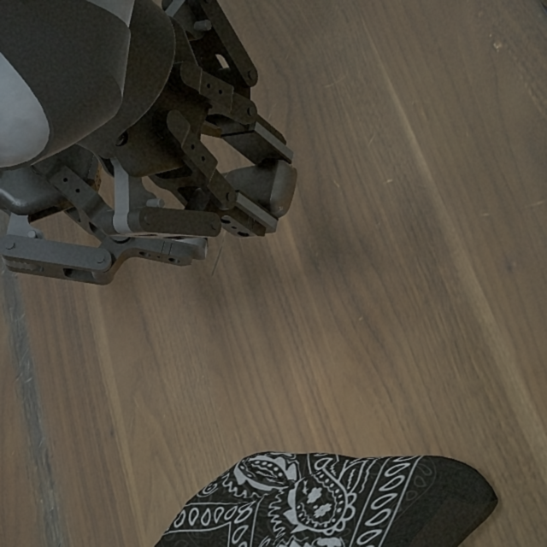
Prompt: The point at (290,342) or the point at (7,291): which one is nearer the camera?
Response: point at (290,342)

Prompt: Camera-to-point at (353,198) range, in metres? Number only.
Response: 0.944

Prompt: depth from camera for the point at (277,62)
(in metres) Number only.
Response: 1.061

Prompt: What distance is the point at (433,286) from the camera at, in metres? Number only.
Response: 0.864

Prompt: What is the Euclidean distance between the point at (290,342) and the point at (7,291), in metres? Number only.
Response: 0.345

Prompt: What distance is the point at (102,358) from the camera at, in metres? Number only.
Response: 1.062

